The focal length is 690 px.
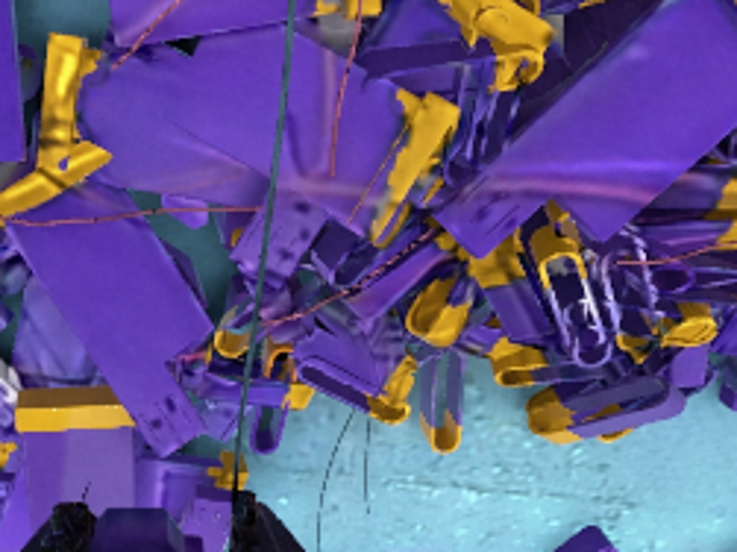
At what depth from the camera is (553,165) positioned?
178 millimetres

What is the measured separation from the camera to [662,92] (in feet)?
0.59

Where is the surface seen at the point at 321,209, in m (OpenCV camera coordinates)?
(-0.014, -0.016, 0.174)

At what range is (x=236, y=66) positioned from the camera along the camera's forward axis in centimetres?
16.2

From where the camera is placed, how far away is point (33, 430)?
0.17 m

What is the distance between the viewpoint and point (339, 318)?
207mm

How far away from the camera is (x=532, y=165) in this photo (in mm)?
177

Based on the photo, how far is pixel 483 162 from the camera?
17.9cm

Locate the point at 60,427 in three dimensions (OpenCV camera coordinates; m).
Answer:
(-0.086, 0.042, 0.174)

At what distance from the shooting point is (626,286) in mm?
203

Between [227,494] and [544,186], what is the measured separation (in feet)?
0.41

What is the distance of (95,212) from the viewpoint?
167 millimetres

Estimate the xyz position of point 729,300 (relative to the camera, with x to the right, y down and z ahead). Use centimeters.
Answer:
(8.7, 0.7, 20.9)

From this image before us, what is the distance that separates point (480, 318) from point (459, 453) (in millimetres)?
63
